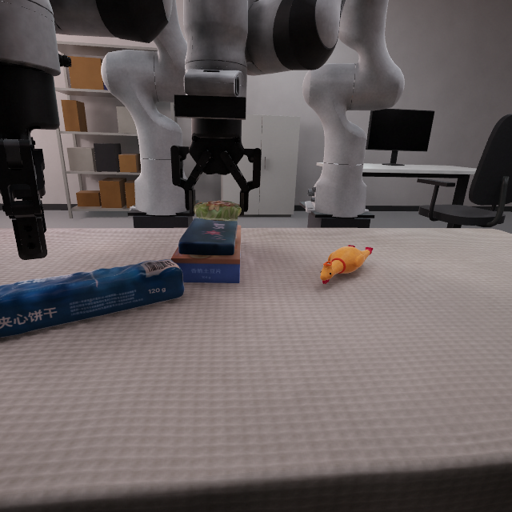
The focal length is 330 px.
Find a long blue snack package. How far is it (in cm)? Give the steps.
Position in the image: (102, 298)
Endpoints: (84, 272), (94, 317)
Apparent span = sqrt((94 - 84)^2 + (317 - 272)^2) = 46 px
Real span: about 5.3 cm
Depth = focal length * real span / apparent span = 330 * 5.3 / 46 = 38.0 cm
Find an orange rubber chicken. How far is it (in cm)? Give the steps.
Position in the image: (338, 259)
Endpoints: (339, 248), (350, 272)
Apparent span = sqrt((350 - 339)^2 + (272 - 248)^2) = 26 px
Real span: about 4.1 cm
Depth = focal length * real span / apparent span = 330 * 4.1 / 26 = 52.0 cm
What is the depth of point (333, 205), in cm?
92.1
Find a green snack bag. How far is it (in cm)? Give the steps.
Position in the image: (206, 212)
Endpoints: (194, 210), (241, 210)
Apparent span = 241 - 194 = 47 px
Real span: about 7.3 cm
Depth = focal length * real span / apparent span = 330 * 7.3 / 47 = 51.3 cm
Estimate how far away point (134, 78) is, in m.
0.772
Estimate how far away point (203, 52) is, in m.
0.436
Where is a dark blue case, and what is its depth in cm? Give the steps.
Position in the image: (191, 242)
Endpoints: (182, 235), (235, 239)
Apparent span = sqrt((235 - 182)^2 + (239 - 235)^2) = 53 px
Real span: about 8.1 cm
Depth = focal length * real span / apparent span = 330 * 8.1 / 53 = 50.4 cm
